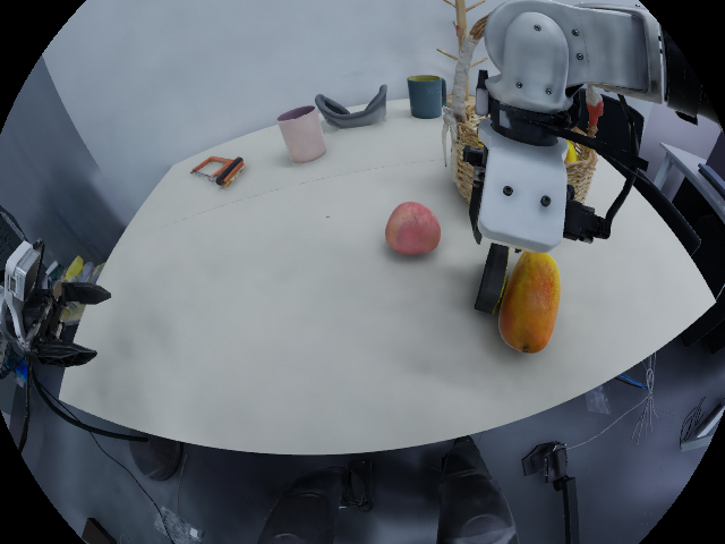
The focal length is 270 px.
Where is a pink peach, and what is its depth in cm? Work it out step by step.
Pixel: (411, 234)
Opposite edges: (385, 228), (440, 228)
Apparent size = 440 - 385 = 55 px
True size ≈ 5.9 cm
Depth = focal length × true size / apparent size = 270 × 5.9 / 55 = 29.0 cm
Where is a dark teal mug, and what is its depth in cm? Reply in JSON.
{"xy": [427, 103], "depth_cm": 50.6}
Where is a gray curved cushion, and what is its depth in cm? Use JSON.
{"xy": [367, 116], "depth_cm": 52.8}
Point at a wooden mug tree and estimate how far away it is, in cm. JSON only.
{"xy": [460, 6], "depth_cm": 37.0}
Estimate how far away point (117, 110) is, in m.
0.50
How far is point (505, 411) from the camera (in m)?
0.18
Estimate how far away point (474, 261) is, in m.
0.28
